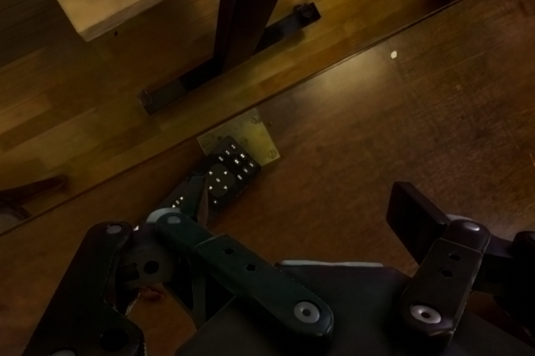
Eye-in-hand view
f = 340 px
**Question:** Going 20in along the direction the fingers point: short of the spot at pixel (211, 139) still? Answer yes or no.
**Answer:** no

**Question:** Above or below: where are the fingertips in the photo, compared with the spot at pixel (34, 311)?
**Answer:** The fingertips appear above the spot at pixel (34, 311) in the photo.

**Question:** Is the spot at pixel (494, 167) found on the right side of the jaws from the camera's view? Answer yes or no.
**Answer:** yes

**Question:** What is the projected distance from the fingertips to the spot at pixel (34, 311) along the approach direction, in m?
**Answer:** Along where the gripper points, the separation between its tips and the spot at pixel (34, 311) is 0.130m.

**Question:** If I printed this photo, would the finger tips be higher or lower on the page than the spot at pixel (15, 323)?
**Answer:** The finger tips are higher in the photo.

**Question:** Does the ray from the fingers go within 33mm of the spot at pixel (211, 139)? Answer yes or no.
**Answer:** no

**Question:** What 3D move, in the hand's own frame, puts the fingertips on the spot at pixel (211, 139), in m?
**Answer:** The TCP reaches the spot at pixel (211, 139) after a tool-frame translation of 0.062m to the left, 0.048m down and 0.227m forward.

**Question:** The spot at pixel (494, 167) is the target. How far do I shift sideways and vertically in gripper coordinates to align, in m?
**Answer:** To center the spot at pixel (494, 167) on the tool axis, the gripper moves 0.295m to the right and 0.090m down.

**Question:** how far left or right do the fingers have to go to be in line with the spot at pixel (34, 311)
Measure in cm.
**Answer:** Centering the tool tip on the spot at pixel (34, 311) calls for a sideways translation of 25.9cm to the left.

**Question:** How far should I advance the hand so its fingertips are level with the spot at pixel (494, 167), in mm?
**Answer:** The spot at pixel (494, 167) lies ahead of the gripper tips, along the gripper axis, by 247mm.

